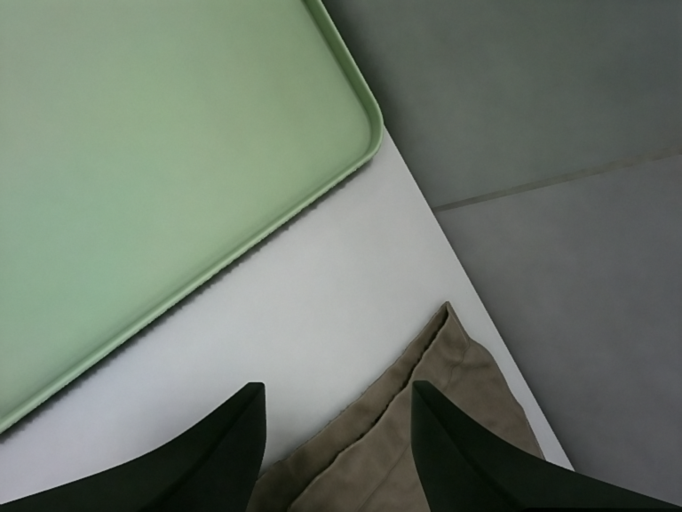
**Is the distance from the camera to point column 609, row 112 greater than the distance to point column 346, row 484?
A. No
B. Yes**
A. No

**whether point column 150, row 31 is farther from the viewer than point column 299, row 99
A. Yes
B. No**
B. No

**Between point column 8, row 187 and point column 511, row 316, which is at greater depth?
A. point column 8, row 187
B. point column 511, row 316**
B. point column 511, row 316

**How far into the scene is point column 61, row 500, counting from the camera?
A. 8.3cm
B. 3.1cm
C. 5.1cm
D. 13.6cm**
C. 5.1cm

